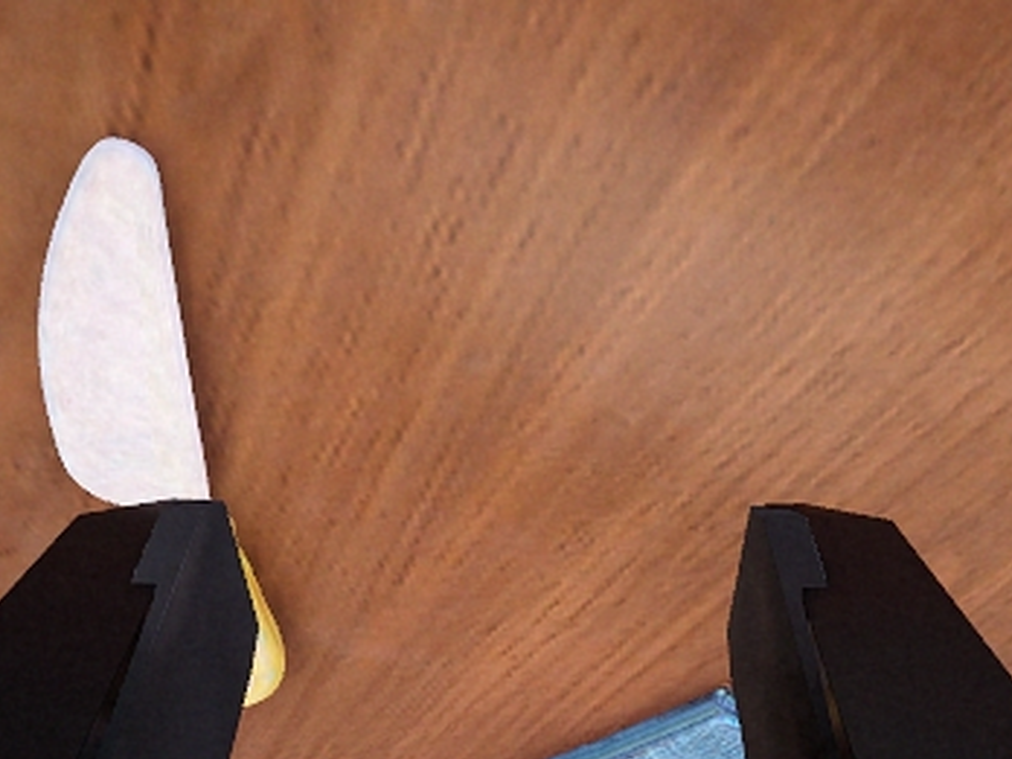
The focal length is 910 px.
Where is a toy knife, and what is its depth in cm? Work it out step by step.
Location: (114, 379)
Edge pixels: (38, 337), (179, 315)
Span in the image = √((179 - 38)² + (337 - 315)²) = 143 px
Real span ≈ 2.5 cm
Distance = focal length × real span / span in the image = 910 × 2.5 / 143 = 15.9 cm
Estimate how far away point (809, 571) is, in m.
0.075
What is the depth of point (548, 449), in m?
0.169
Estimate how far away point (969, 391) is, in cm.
15.9
